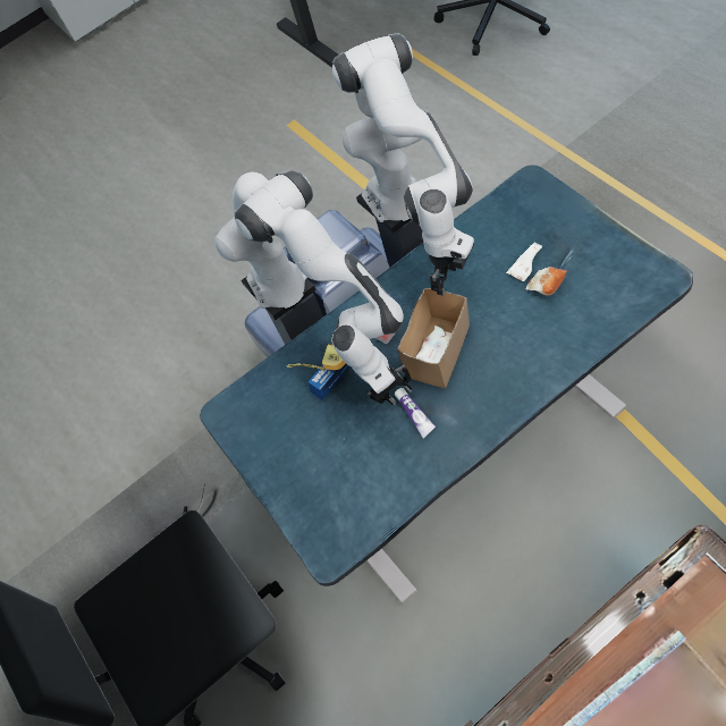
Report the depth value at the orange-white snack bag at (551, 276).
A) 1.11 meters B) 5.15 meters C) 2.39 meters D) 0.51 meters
C

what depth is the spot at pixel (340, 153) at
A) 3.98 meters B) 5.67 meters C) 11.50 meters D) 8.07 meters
A

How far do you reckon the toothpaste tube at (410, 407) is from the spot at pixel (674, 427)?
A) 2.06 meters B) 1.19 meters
B

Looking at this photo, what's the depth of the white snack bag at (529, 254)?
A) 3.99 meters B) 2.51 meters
B

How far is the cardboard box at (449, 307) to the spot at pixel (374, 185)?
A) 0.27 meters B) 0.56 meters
B

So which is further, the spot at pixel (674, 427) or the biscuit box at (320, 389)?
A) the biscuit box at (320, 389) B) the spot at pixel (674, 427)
B

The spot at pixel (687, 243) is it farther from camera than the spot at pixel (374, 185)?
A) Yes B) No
A

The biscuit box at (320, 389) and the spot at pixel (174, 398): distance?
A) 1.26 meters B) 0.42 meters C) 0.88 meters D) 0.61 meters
A

